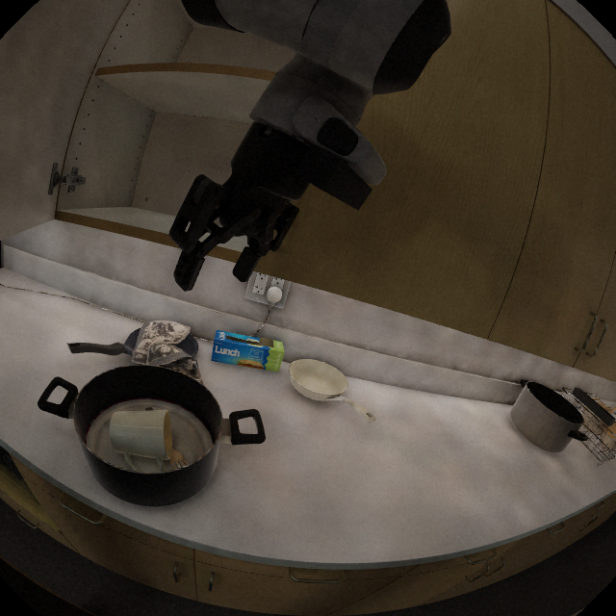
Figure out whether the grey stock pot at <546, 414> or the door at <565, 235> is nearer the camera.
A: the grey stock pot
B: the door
B: the door
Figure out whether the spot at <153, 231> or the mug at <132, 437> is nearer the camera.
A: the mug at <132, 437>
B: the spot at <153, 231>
A: the mug at <132, 437>
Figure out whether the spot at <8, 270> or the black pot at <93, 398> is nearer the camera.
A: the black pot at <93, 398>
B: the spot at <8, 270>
A: the black pot at <93, 398>
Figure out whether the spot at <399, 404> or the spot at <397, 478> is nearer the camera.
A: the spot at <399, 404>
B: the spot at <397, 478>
B: the spot at <397, 478>
